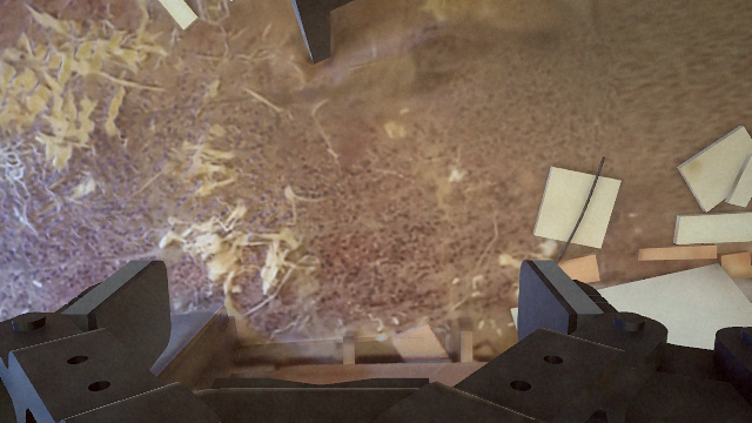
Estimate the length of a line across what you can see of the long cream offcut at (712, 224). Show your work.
Actual size ~ 6.0 cm
Edges: (712, 213), (713, 242)
Size in pixels = sqrt((713 - 712)**2 + (242 - 213)**2) = 29 px
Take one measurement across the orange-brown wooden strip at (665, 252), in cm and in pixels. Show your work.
Actual size ~ 15.7 cm
Edges: (635, 254), (716, 250)
Size in pixels = sqrt((716 - 635)**2 + (254 - 250)**2) = 81 px
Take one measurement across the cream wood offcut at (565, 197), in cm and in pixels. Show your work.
Actual size ~ 14.3 cm
Edges: (554, 239), (573, 170)
Size in pixels = sqrt((573 - 554)**2 + (239 - 170)**2) = 72 px
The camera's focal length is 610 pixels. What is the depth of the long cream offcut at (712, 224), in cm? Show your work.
Depth = focal length * actual size / size in pixels = 610 * 6.0 / 29 = 126.2 cm
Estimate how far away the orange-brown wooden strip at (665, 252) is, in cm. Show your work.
Depth = focal length * actual size / size in pixels = 610 * 15.7 / 81 = 118.2 cm
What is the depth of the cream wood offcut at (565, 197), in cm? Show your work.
Depth = focal length * actual size / size in pixels = 610 * 14.3 / 72 = 121.2 cm
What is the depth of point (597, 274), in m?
1.238
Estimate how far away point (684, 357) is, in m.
0.102
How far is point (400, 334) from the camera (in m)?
1.292
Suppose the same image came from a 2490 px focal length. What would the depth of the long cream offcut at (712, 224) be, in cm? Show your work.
Depth = focal length * actual size / size in pixels = 2490 * 6.0 / 29 = 515.2 cm
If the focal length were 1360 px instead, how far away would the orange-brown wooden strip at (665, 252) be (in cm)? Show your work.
Depth = focal length * actual size / size in pixels = 1360 * 15.7 / 81 = 263.6 cm
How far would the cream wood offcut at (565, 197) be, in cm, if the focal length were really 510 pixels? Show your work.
Depth = focal length * actual size / size in pixels = 510 * 14.3 / 72 = 101.3 cm
